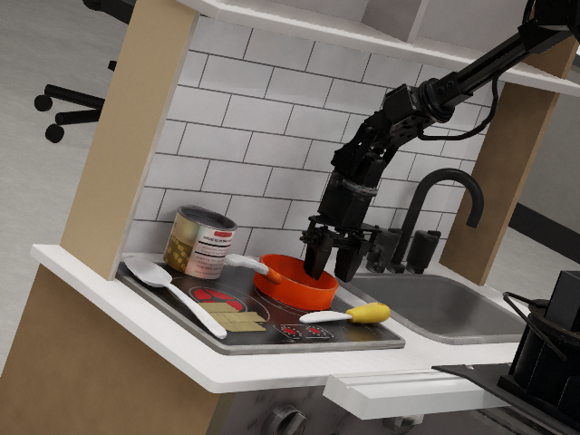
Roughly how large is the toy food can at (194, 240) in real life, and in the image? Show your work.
Real size ~ 6.2 cm
Edges: (170, 232), (228, 252)
Size in the image = sqrt((228 - 170)**2 + (252 - 232)**2) = 61 px
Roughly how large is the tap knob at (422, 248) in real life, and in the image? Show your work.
Real size ~ 4.9 cm
Edges: (416, 267), (429, 230)
Size in the image = sqrt((429 - 416)**2 + (267 - 230)**2) = 39 px
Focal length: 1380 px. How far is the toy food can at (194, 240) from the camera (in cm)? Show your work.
Depth = focal length * real size / size in the image = 1380 * 6.2 / 61 = 140.3 cm
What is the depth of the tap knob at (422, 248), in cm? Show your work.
Depth = focal length * real size / size in the image = 1380 * 4.9 / 39 = 173.4 cm
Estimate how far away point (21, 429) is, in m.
1.37
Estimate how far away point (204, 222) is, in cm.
143.4
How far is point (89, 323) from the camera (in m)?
1.32
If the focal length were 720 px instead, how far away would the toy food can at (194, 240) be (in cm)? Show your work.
Depth = focal length * real size / size in the image = 720 * 6.2 / 61 = 73.2 cm
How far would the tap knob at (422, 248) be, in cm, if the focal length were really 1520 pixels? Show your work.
Depth = focal length * real size / size in the image = 1520 * 4.9 / 39 = 191.0 cm
